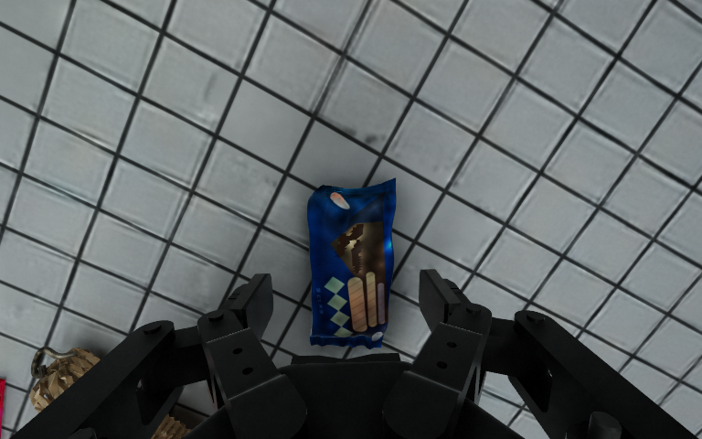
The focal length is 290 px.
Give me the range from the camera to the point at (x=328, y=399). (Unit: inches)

About 2.7 inches

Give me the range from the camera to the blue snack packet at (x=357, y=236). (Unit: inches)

About 6.7 inches

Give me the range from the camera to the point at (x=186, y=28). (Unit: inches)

About 6.4 inches

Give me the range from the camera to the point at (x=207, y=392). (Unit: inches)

About 8.4 inches

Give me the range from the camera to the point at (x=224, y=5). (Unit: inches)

About 6.3 inches

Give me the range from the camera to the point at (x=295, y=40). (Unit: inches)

About 6.5 inches

